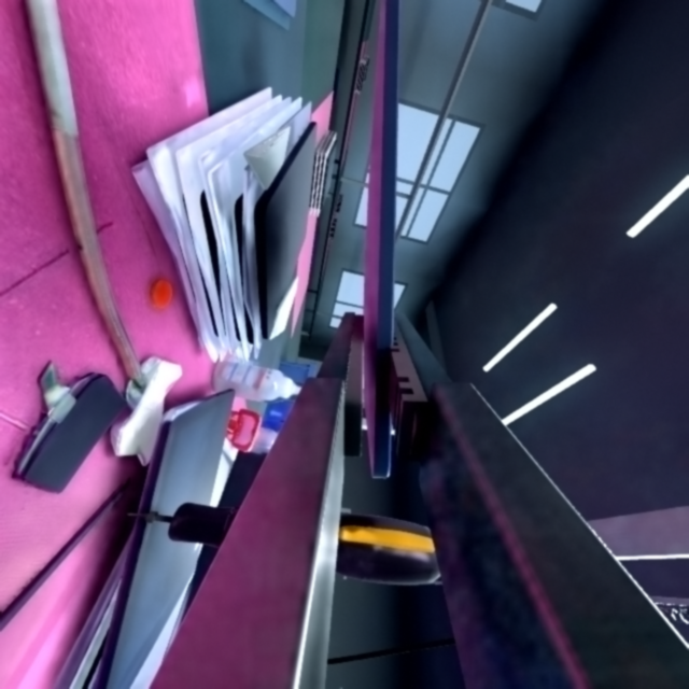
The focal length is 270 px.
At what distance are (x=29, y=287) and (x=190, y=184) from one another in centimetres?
10.9

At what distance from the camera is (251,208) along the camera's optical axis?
0.203m

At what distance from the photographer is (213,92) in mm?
240

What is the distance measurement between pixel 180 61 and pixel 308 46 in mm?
521

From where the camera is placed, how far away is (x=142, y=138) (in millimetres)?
172

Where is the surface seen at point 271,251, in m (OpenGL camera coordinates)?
(-0.068, 0.088, -0.253)

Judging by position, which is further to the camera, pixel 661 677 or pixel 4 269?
pixel 4 269

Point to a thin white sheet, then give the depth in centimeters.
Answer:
[228, 169], 18.0 centimeters

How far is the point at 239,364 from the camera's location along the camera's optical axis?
39.2 cm

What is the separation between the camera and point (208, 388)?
375 mm

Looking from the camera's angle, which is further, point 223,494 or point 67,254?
point 223,494

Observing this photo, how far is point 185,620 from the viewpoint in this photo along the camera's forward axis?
15mm

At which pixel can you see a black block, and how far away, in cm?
[68,449], 15.8 cm

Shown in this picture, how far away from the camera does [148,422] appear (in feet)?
0.728

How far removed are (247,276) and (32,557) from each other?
21.7cm

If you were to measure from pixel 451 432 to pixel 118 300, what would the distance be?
0.738 feet

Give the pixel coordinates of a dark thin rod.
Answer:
(24, 598)

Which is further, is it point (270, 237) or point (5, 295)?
point (270, 237)

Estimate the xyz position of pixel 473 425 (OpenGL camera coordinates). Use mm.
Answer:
(15, -9, -30)

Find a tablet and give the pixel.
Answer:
(276,265)

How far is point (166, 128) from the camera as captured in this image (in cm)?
19.1
